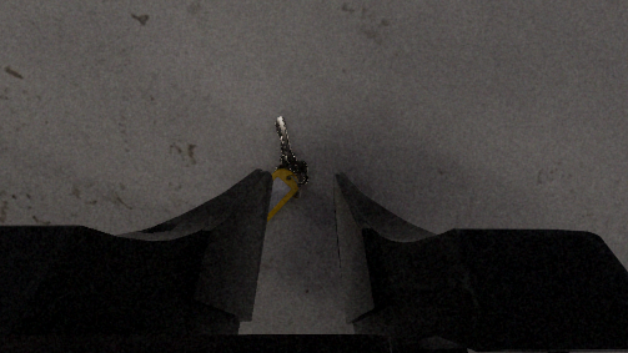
(1) Can you see if the key at (x=282, y=182) is left of the fingertips?
Solution: yes
(2) Determine whether the gripper is lined up with the spot at (x=430, y=5) to a tolerance of 4 centimeters.
Solution: no
(3) Whether the spot at (x=152, y=190) is to the gripper's right.
Solution: no
(4) How far ahead of the fingertips, in the direction they point, is the key at (x=282, y=182), in centimetres?
Solution: 2.2
(5) Along the gripper's axis, how far is the spot at (x=152, y=190) ahead of the jaws, in centimetres?
Solution: 1.9
